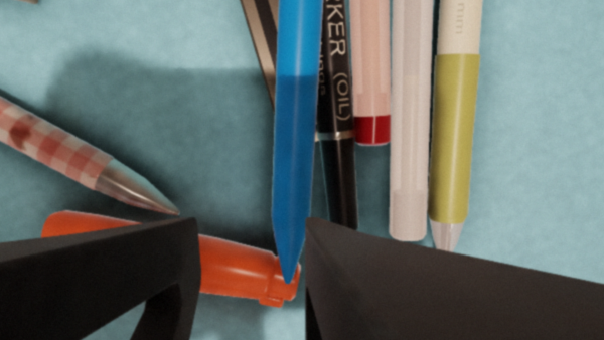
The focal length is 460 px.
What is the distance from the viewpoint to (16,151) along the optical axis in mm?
133

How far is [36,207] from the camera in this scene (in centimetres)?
13.6

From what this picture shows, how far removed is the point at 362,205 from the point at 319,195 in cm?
1.3

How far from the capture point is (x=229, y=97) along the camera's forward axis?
130 mm

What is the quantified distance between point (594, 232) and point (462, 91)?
0.207 feet

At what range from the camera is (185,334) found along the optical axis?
80 mm

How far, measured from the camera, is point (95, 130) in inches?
5.20

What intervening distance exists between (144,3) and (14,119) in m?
0.046

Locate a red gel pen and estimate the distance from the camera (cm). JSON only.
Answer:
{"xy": [374, 11], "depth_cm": 11.6}

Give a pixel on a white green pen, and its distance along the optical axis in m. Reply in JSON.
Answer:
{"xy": [450, 80], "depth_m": 0.118}

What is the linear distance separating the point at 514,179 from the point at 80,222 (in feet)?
0.406

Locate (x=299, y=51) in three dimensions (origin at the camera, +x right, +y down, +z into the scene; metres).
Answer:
(-0.001, -0.028, 0.108)

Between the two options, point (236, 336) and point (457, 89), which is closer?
point (457, 89)

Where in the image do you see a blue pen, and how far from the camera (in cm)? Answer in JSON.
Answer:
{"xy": [299, 101], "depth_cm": 11.1}

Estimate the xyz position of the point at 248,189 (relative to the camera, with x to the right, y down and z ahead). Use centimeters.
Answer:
(-1.6, 0.6, 13.5)

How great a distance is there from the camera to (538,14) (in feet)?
0.413

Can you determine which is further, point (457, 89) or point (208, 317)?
point (208, 317)

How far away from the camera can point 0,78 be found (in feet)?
0.426

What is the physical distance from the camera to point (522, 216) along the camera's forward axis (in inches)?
5.33
